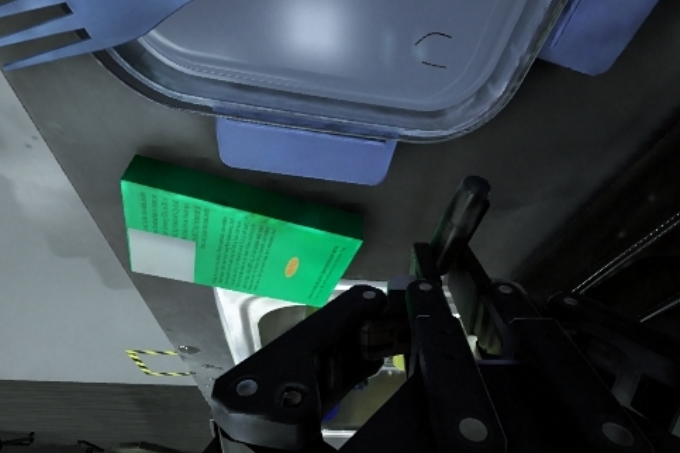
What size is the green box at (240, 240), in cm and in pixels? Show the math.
Actual size ≈ 12.7 cm
Opposite edges: (124, 209), (346, 269)
Apparent size = sqrt((346 - 124)^2 + (269 - 209)^2) = 230 px
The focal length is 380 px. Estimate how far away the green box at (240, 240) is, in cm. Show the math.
Distance from the camera = focal length * actual size / apparent size = 380 * 12.7 / 230 = 21.0 cm
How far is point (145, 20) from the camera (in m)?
0.128
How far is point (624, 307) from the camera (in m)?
0.187
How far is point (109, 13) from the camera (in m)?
0.125
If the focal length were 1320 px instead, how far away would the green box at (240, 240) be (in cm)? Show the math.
Distance from the camera = focal length * actual size / apparent size = 1320 * 12.7 / 230 = 72.9 cm
